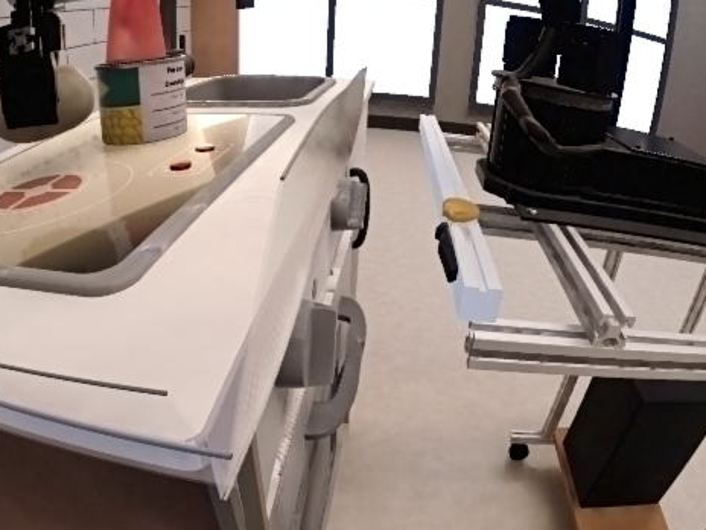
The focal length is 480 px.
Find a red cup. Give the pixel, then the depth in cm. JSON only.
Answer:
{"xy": [145, 34], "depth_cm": 27.3}

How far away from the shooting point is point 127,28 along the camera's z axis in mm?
265

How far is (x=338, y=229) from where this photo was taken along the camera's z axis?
36.6 centimetres

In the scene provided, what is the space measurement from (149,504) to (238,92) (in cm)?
59.5

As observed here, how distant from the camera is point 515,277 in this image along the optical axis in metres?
1.58

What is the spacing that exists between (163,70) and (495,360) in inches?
10.44

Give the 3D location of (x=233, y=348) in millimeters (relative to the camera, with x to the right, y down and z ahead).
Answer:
(-32, 22, 123)

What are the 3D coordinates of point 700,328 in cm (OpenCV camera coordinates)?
(119.1, 20.2, 134.2)

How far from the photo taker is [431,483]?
2.771 feet

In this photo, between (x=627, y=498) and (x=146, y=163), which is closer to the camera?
(x=146, y=163)

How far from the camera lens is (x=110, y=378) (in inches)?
4.27

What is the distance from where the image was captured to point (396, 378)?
1113 millimetres

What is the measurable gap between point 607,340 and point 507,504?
0.71m

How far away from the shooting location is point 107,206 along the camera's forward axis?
19.7 cm

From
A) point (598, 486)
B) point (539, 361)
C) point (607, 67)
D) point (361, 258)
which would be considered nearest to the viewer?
point (539, 361)

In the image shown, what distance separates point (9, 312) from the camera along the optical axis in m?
0.13

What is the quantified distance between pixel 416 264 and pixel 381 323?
38.0 cm

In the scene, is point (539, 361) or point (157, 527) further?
point (539, 361)
